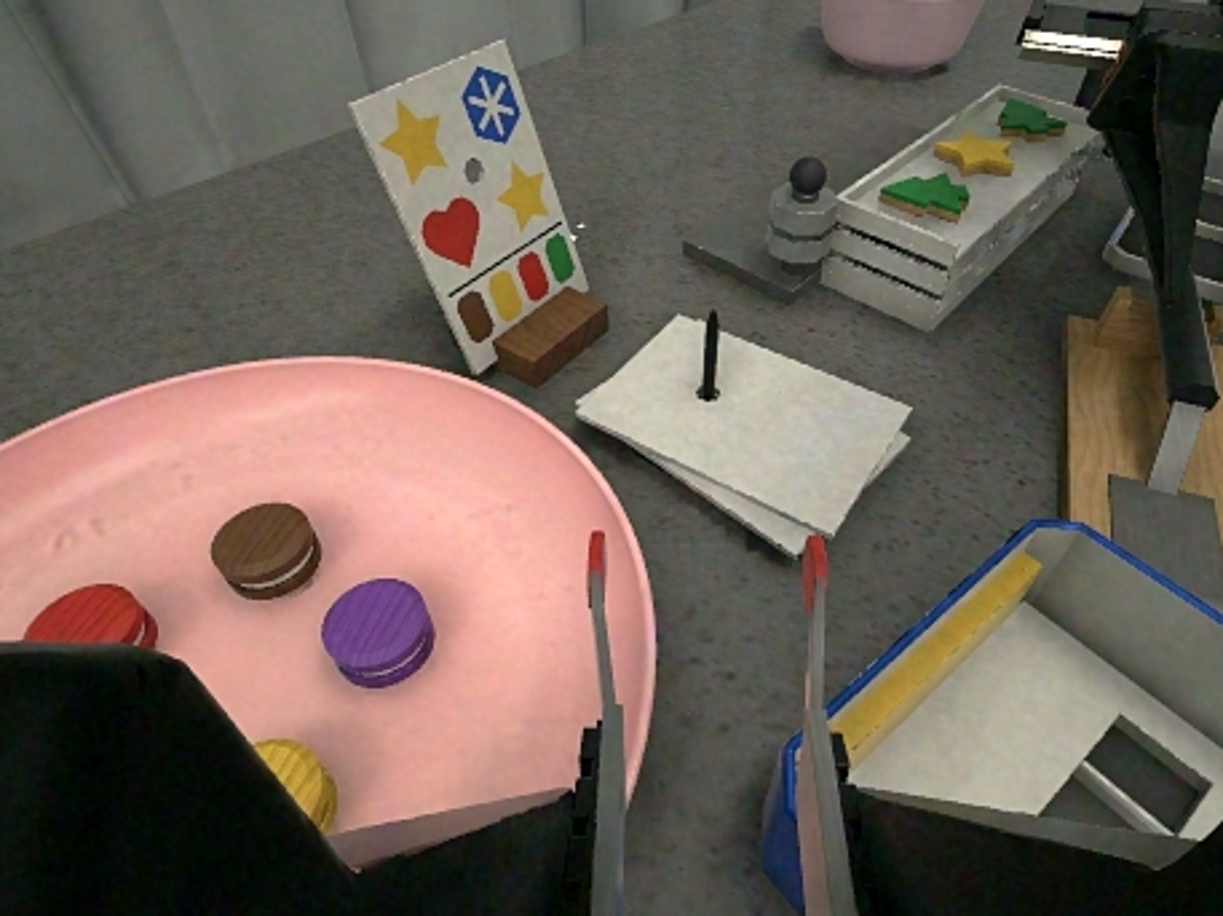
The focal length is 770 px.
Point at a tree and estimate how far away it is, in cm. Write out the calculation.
Location: (1026, 129)
Endpoints: (998, 115), (1060, 136)
Apparent size = √((1060 − 998)² + (136 − 115)²) = 65 px
Actual size ≈ 3.2 cm
Depth = focal length × actual size / apparent size = 770 × 3.2 / 65 = 37.9 cm
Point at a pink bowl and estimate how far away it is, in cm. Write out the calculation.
Location: (895, 4)
Endpoints: (822, 10), (978, 10)
Apparent size = 978 − 822 = 156 px
Actual size ≈ 10.2 cm
Depth = focal length × actual size / apparent size = 770 × 10.2 / 156 = 50.3 cm
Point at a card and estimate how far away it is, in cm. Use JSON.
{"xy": [777, 531], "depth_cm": 25.1}
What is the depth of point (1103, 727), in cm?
20.8
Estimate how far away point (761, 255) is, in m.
0.36
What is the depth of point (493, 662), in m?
0.22
